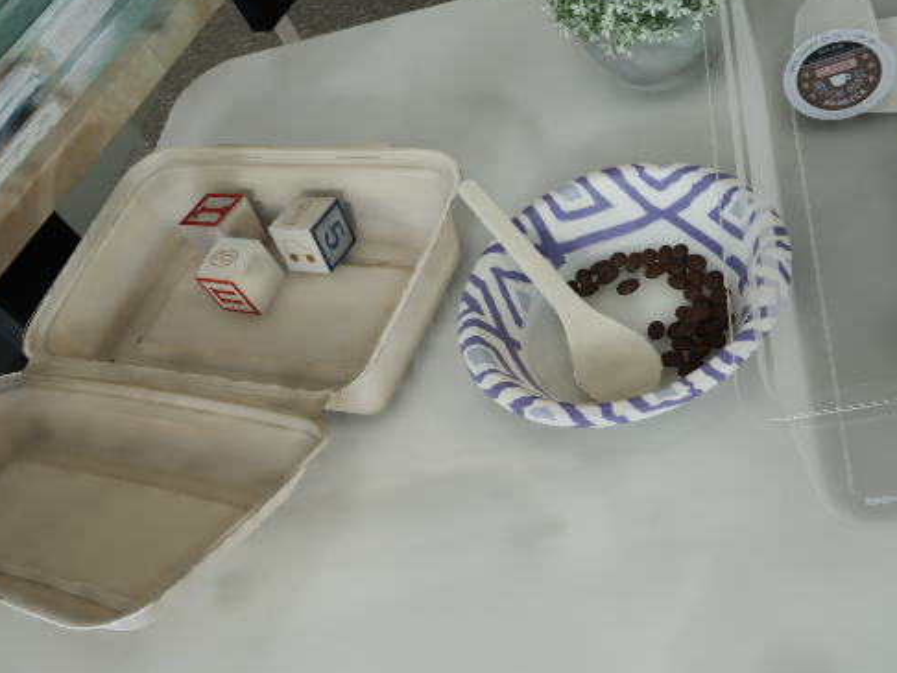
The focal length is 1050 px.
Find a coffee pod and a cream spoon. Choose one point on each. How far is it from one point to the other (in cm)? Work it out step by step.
Coffee pod: pixel (855, 65), depth ≈ 48.9 cm
Cream spoon: pixel (635, 371), depth ≈ 47.5 cm
Difference in the image plane ≈ 17.7 cm
Depth difference = 48.9 - 47.5 = 1.4 cm
Total distance = sqrt(difference in the image plane^2 + depth difference^2) = sqrt(17.7^2 + 1.4^2) = 17.8 cm
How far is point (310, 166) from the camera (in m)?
0.584
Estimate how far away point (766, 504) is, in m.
0.421
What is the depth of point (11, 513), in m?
0.496
